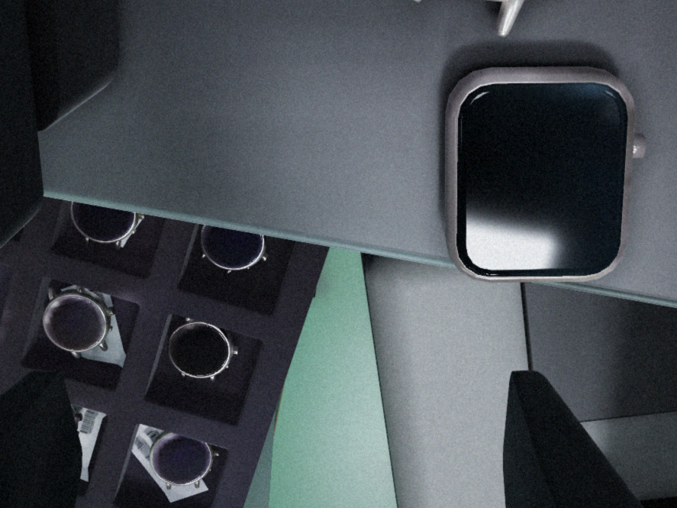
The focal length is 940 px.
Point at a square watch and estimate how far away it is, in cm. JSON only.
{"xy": [502, 198], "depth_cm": 18.6}
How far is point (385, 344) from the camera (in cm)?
85.8
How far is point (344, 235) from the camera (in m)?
0.200
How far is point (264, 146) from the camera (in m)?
0.195
